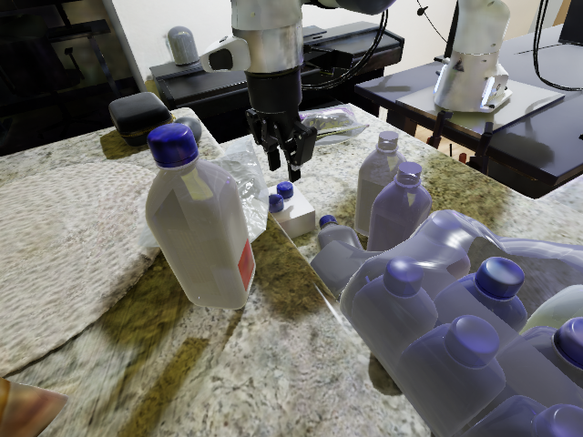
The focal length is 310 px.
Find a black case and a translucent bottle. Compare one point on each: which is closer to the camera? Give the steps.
Black case: at (133, 118), depth ≈ 54.5 cm
Translucent bottle: at (211, 208), depth ≈ 22.1 cm
Compare the depths: 22.1 < 54.5
Closer to the camera: translucent bottle
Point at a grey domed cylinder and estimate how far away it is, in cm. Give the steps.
Pixel: (182, 46)
Edge pixels: (170, 47), (194, 41)
Apparent size = √((194 − 170)² + (47 − 41)²) = 25 px
True size ≈ 12.4 cm
Depth = focal length × true size ÷ apparent size = 310 × 12.4 ÷ 25 = 153.8 cm
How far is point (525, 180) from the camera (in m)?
1.362
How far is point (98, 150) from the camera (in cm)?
58.4
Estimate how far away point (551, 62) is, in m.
1.130
